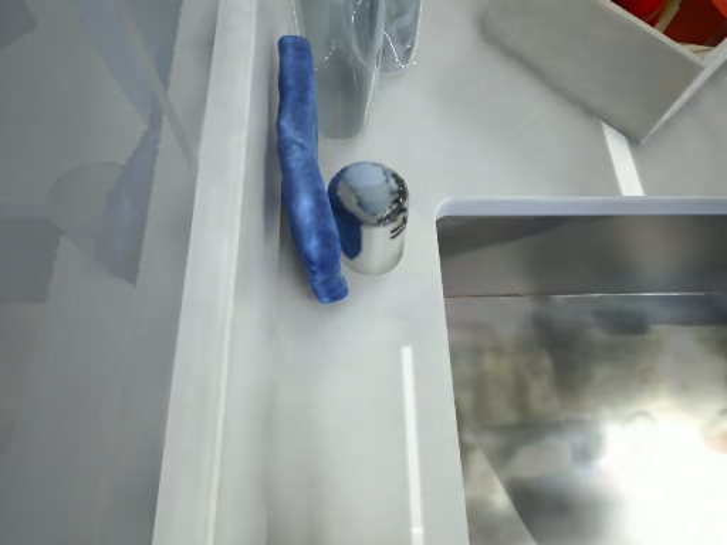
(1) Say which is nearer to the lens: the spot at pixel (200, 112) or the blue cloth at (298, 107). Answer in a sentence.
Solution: The spot at pixel (200, 112) sits closer.
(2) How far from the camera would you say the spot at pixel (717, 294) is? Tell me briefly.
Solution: Looks like 0.457 m.
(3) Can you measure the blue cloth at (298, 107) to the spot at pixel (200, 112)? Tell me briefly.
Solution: About 0.060 m, straight-line.
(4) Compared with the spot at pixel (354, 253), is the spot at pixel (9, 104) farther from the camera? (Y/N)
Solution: N
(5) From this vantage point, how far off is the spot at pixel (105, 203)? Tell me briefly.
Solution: Roughly 0.098 m from the viewpoint.
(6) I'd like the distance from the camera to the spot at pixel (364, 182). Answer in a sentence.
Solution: The camera is 0.223 m from the spot at pixel (364, 182).
